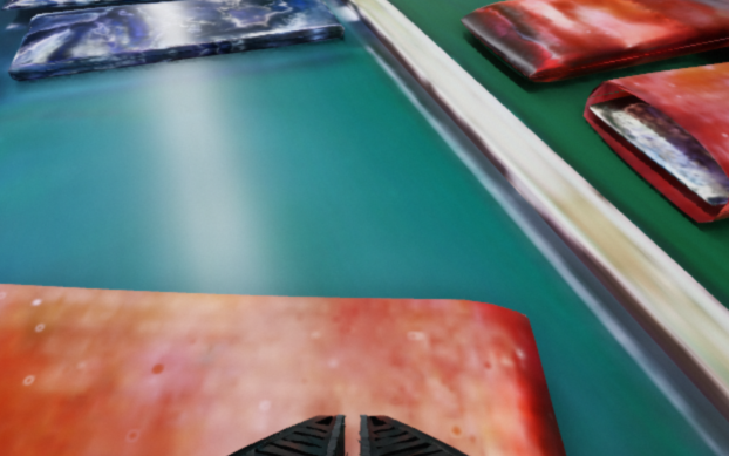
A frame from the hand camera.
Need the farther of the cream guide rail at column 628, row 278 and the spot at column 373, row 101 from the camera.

spot at column 373, row 101

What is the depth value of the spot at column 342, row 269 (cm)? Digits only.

17.8

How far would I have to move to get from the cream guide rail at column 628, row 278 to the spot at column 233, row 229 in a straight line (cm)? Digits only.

14.3

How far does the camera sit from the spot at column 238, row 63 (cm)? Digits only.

29.8

